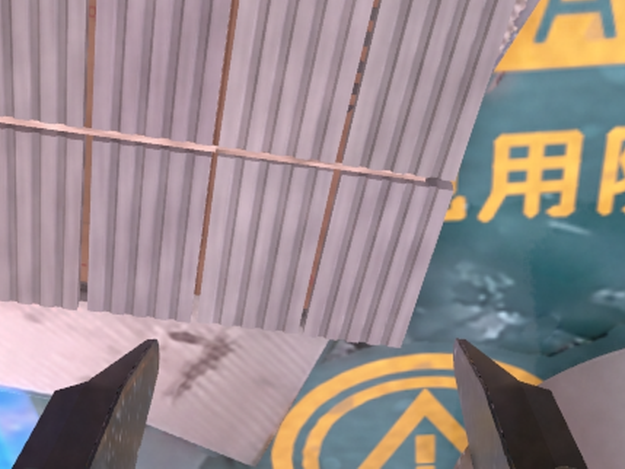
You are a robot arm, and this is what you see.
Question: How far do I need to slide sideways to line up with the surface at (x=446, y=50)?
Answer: right by 4.9 centimeters

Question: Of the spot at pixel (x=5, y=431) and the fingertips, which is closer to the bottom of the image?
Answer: the spot at pixel (x=5, y=431)

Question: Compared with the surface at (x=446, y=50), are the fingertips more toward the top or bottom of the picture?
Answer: bottom

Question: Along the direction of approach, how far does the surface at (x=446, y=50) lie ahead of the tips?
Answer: roughly 15.3 centimeters

